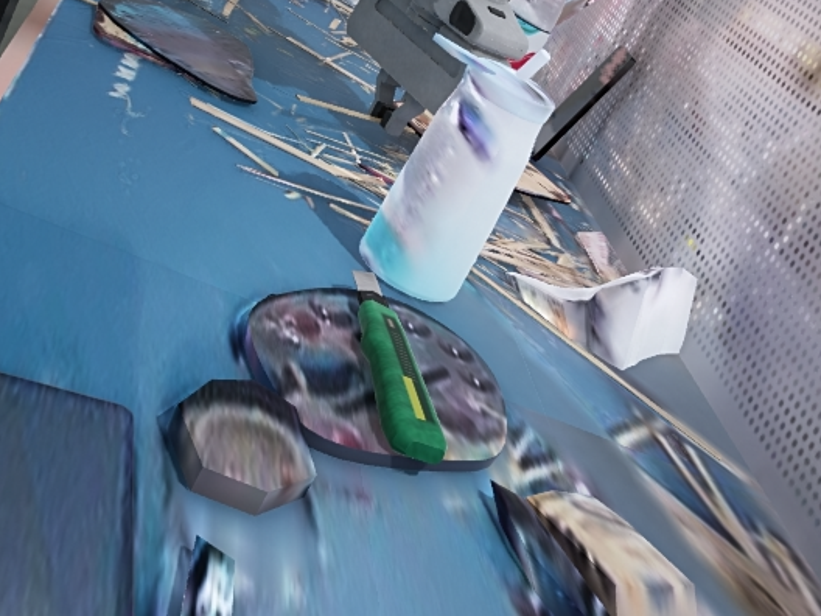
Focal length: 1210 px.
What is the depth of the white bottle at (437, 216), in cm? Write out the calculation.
Real size ≈ 14.7 cm
Opposite edges: (396, 288), (500, 107)
Size in pixels = √((500 − 396)² + (288 − 107)²) = 209 px
Distance from the camera = focal length × real size ÷ size in pixels = 1210 × 14.7 ÷ 209 = 85.1 cm
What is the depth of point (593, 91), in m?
1.390
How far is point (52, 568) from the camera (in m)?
0.437
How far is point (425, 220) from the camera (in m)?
0.836
